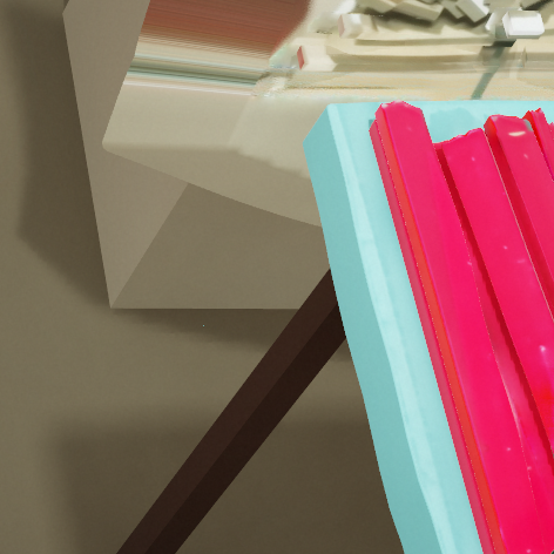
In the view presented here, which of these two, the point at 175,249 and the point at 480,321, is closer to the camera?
the point at 480,321

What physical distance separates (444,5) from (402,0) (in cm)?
4.6

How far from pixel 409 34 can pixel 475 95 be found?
16.0 centimetres

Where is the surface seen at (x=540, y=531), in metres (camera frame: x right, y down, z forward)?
(0.228, 0.220, 2.322)

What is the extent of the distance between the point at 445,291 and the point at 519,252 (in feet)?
0.280

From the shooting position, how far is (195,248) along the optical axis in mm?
3403

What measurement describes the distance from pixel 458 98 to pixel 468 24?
0.117 m

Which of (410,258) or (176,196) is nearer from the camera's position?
(410,258)

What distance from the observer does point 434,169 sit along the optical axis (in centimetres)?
247.2

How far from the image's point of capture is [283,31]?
9.446ft

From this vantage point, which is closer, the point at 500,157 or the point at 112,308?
the point at 500,157

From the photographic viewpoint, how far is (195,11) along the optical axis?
3.005 meters

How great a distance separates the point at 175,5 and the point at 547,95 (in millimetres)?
433

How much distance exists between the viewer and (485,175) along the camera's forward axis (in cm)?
247.6

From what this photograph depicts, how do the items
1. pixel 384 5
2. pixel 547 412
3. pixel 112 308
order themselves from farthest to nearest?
pixel 112 308
pixel 384 5
pixel 547 412

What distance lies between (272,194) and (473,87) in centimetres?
30.3

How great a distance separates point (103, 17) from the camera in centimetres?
354.9

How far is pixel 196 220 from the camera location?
3335 millimetres

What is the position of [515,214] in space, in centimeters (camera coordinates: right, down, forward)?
(22.1, -5.8, 247.9)

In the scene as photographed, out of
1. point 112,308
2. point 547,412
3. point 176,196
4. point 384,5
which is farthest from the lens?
point 112,308

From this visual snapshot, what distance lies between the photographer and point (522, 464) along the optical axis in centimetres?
234.9

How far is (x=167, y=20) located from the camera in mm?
3055

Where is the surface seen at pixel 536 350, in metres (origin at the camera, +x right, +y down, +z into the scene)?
(0.233, 0.066, 2.407)
